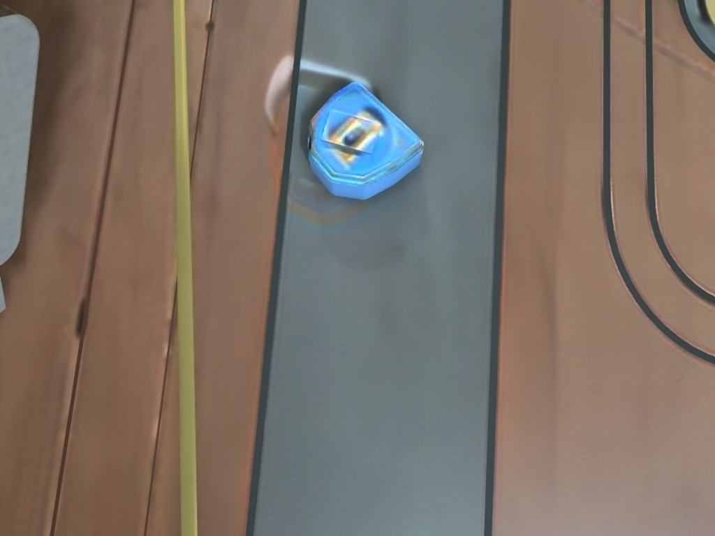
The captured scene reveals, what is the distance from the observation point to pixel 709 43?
0.437 m

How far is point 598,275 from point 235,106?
250 millimetres

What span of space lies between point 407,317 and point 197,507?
16.3cm

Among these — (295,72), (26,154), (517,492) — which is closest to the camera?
(26,154)

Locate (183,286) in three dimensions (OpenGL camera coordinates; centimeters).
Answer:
(-10.5, -1.1, -41.0)

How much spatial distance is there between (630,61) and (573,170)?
8.4 centimetres

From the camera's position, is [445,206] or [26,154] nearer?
[26,154]

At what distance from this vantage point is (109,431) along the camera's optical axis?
1.296 feet

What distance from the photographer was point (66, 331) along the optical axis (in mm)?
407

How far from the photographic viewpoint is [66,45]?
445mm

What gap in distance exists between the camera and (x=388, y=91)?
43.4cm

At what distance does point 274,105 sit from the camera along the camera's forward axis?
0.434 metres

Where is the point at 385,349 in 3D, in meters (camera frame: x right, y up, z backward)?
(0.017, -0.048, -0.402)

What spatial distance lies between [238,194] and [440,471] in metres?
0.206

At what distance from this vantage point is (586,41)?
43.9 centimetres

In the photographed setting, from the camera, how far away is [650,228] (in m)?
0.413

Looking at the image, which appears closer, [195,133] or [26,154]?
[26,154]
